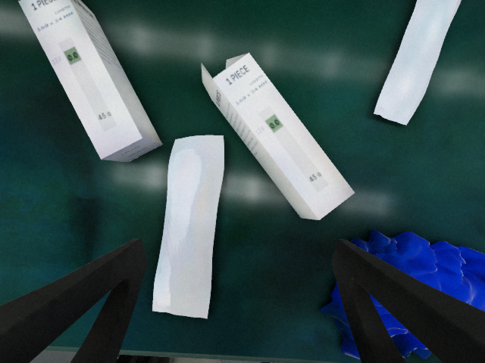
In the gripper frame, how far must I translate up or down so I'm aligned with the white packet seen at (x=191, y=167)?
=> 1.5 cm down
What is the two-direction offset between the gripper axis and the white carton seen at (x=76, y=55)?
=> 14.8 cm left, 8.1 cm up
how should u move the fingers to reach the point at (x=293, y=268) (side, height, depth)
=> 5.7 cm right, 12.5 cm down, 10.2 cm forward
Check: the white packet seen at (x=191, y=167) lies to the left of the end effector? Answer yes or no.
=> yes
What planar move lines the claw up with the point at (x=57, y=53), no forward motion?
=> 16.6 cm left, 8.3 cm up
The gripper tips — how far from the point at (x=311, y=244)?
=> 17.2 cm
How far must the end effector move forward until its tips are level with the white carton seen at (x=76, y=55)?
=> 15.8 cm
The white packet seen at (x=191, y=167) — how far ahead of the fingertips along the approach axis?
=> 12.8 cm
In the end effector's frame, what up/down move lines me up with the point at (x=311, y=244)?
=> 10.2 cm down
